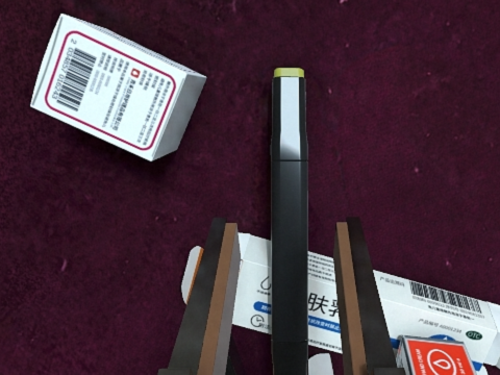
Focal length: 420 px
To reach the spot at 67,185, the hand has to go left.
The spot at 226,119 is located 0.080 metres from the end effector's fingertips.
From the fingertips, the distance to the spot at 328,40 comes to 0.095 metres.
